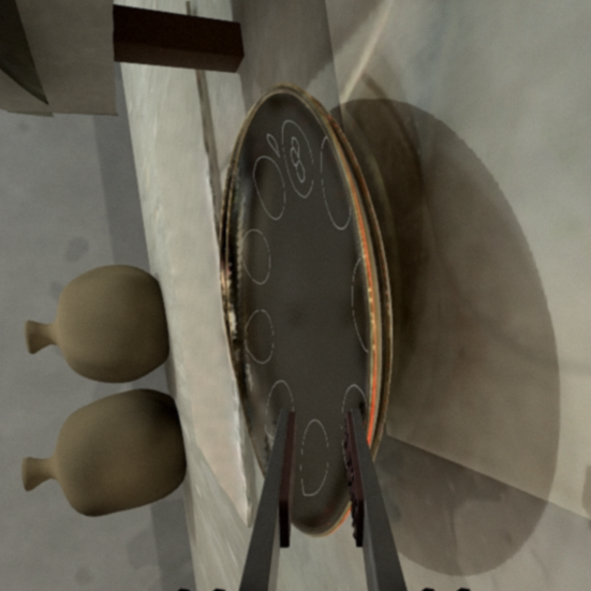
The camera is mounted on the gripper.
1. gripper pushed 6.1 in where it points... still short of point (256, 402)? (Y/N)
Y.
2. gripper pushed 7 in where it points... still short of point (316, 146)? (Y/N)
N.
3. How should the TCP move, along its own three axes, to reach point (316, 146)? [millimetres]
Left: 1 mm; up: 125 mm; forward: 136 mm.
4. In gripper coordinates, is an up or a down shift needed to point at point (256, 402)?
Down.
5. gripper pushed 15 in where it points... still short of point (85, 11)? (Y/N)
N.
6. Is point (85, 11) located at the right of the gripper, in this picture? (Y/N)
N.
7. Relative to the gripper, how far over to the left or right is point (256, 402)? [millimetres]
Left: 64 mm.
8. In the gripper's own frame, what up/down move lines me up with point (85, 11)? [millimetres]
Up: 236 mm.
